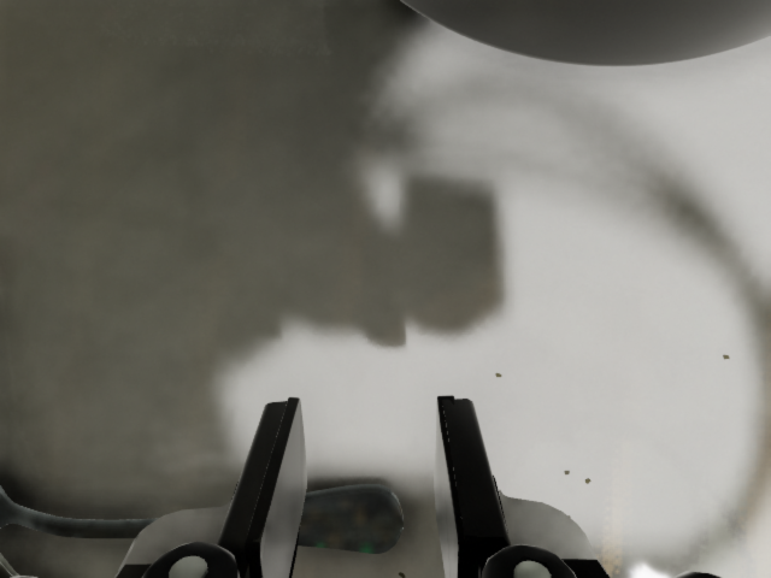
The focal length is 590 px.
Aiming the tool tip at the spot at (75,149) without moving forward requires 3.4 inches left and 1.8 inches up.
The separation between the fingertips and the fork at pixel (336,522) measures 2.1 inches.
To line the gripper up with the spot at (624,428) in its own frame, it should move 2.6 inches right and 0.8 inches down.
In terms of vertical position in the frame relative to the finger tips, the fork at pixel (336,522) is further down.
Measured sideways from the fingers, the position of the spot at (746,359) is 3.8 inches right.
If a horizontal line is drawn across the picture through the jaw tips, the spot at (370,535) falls below it.
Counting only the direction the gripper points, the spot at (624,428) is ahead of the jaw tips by 1.3 inches.
